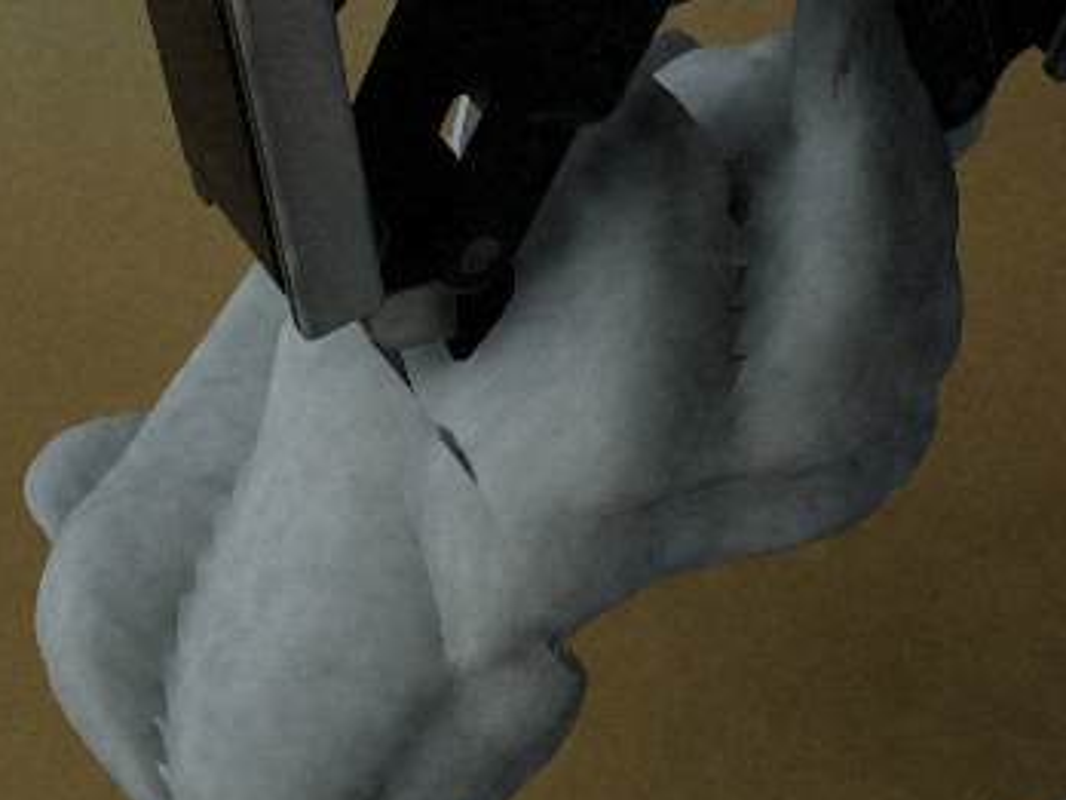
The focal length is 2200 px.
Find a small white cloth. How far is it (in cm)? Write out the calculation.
Location: (415, 586)
Edge pixels: (105, 769), (924, 86)
Span in the image = √((924 - 105)² + (769 - 86)²) = 1066 px
True span ≈ 14.2 cm
Depth = focal length · true span / span in the image = 2200 · 14.2 / 1066 = 29.3 cm
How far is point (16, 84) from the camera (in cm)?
63.8
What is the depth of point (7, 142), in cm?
62.3
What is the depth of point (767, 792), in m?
0.471
